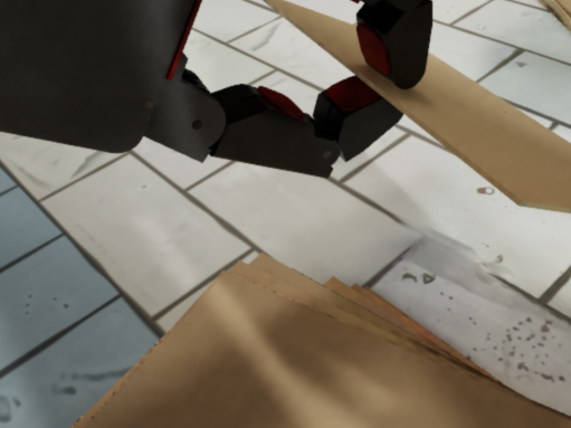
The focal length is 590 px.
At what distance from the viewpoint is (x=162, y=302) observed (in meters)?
0.59

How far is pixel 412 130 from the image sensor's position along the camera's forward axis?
0.75 m

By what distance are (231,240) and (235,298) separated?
0.529 feet

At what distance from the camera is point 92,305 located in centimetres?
60.3

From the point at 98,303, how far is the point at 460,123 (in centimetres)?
40.6

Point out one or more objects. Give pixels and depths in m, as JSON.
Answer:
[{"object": "brown board", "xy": [254, 277], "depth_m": 0.513}, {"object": "tan board", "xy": [492, 149], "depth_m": 0.343}]

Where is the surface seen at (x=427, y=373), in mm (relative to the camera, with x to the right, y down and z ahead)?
(101, 114, 415)

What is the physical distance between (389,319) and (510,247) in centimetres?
16.9

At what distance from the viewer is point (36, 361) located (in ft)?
1.84

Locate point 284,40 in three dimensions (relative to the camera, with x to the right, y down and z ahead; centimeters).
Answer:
(-0.1, -28.4, 97.5)

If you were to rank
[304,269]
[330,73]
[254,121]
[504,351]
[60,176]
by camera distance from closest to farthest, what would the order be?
[254,121]
[504,351]
[304,269]
[60,176]
[330,73]

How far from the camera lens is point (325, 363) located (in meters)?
0.43

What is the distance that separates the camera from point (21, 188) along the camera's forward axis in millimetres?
764

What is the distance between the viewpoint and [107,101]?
0.31 meters

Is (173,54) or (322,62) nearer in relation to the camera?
(173,54)

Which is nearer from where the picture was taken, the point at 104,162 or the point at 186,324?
the point at 186,324

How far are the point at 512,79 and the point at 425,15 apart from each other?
0.50 metres

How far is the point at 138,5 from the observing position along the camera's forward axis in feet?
0.94
